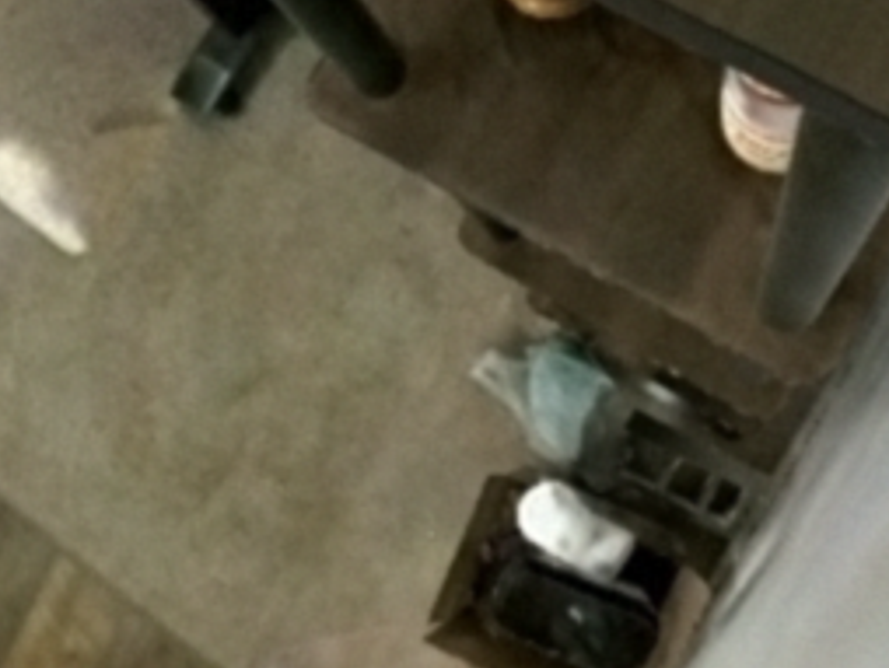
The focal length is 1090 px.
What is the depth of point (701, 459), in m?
1.355
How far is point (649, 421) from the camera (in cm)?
136.8
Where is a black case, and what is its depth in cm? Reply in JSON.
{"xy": [558, 617], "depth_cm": 126.6}
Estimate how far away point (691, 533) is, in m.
1.534
